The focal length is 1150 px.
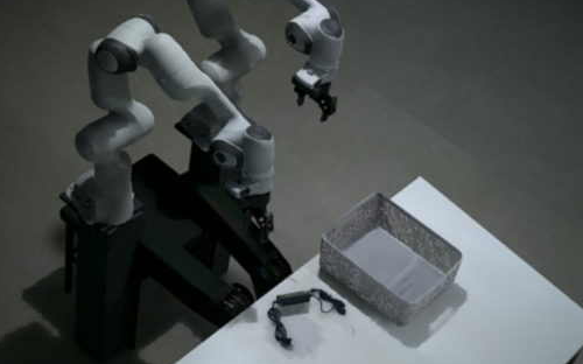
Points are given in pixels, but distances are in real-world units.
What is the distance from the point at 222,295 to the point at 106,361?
0.66 m

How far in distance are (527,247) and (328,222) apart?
0.83m

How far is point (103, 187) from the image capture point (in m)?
3.46

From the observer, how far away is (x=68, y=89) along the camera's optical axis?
16.348 feet

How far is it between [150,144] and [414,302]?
1867mm

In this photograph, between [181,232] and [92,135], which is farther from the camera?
[181,232]

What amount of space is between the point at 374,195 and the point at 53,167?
1629 mm

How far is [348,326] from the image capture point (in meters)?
3.37

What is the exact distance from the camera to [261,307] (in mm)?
3367

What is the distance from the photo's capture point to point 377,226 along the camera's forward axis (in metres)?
3.65

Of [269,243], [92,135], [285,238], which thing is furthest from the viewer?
[285,238]

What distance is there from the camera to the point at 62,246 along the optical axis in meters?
4.38

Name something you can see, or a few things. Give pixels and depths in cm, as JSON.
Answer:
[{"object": "black power cord", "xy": [301, 295], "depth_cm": 335.5}, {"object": "gray container", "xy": [353, 264], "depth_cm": 336.9}]

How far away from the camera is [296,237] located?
4594mm

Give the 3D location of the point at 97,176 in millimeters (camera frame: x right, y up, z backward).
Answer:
(-580, 16, -3449)

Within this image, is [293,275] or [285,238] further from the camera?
[285,238]

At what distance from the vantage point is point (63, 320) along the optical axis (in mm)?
4149

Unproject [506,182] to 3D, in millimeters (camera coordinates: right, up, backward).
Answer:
(931, -3, -4997)
